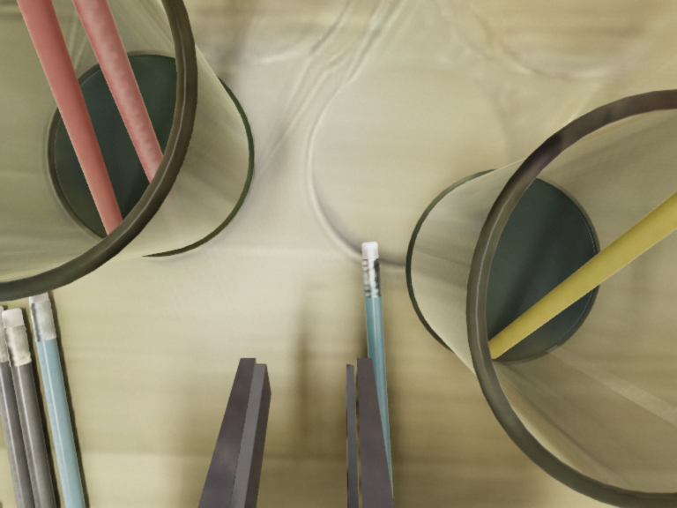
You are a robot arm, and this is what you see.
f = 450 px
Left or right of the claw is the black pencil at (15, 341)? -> Confirmed: left.
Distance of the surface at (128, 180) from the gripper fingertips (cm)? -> It measures 11.9 cm.
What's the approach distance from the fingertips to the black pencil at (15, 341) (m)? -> About 0.045 m.
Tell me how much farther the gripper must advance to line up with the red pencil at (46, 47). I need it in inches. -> I'd say 1.7 in.
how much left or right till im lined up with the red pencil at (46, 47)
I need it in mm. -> About 63 mm left, I think.
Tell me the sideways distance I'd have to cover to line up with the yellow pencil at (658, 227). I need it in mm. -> 89 mm right, roughly.
